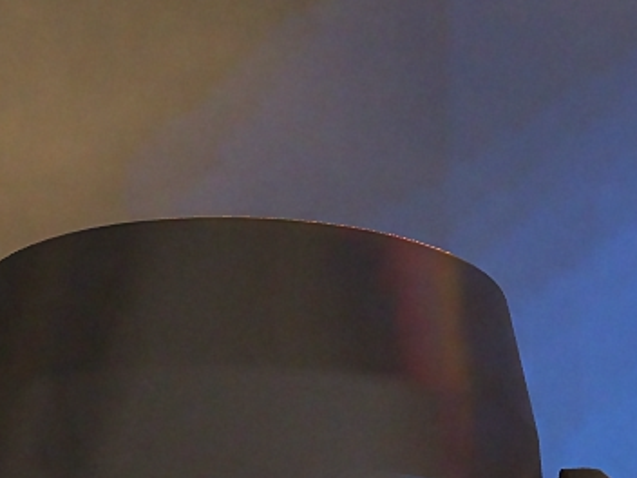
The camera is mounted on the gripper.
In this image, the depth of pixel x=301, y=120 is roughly 0.271 m.
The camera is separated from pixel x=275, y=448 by 0.096 m.
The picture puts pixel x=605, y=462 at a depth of 0.318 m.
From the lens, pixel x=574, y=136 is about 0.271 m away.
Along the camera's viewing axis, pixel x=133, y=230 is 0.103 m out.
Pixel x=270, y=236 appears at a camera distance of 0.102 m.
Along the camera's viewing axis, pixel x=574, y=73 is 0.263 m out.
